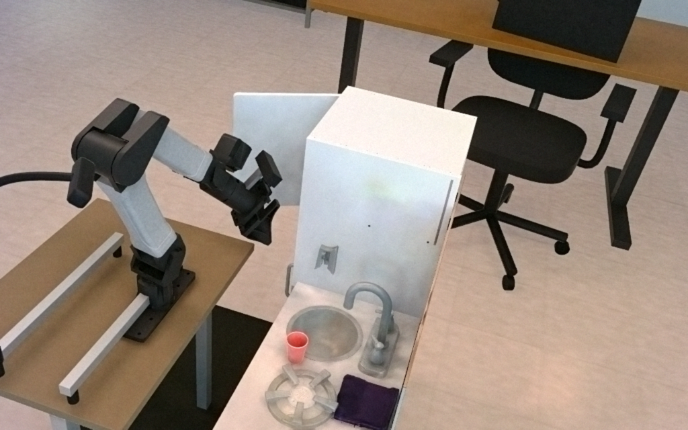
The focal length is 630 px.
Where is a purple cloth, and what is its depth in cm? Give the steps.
Pixel: (356, 407)
Endpoints: (337, 396), (393, 413)
Size in pixels = sqrt((393 - 337)^2 + (413 - 396)^2) = 59 px
Actual size: about 10.8 cm
Depth = focal length * actual size / size in pixels = 630 * 10.8 / 59 = 115.3 cm
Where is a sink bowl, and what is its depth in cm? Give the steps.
Pixel: (337, 336)
Endpoints: (286, 333), (362, 333)
Size in pixels = 362 - 286 = 76 px
Actual size: about 16.3 cm
Depth = focal length * actual size / size in pixels = 630 * 16.3 / 76 = 135.1 cm
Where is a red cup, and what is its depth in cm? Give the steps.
Pixel: (299, 346)
Endpoints: (297, 331), (297, 363)
Size in pixels = 363 - 331 = 32 px
Actual size: about 6.2 cm
Depth = focal length * actual size / size in pixels = 630 * 6.2 / 32 = 122.1 cm
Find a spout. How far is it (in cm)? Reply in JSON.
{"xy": [351, 297], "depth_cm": 125.4}
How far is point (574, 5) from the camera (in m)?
2.240
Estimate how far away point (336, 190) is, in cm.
129.2
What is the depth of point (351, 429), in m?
1.150
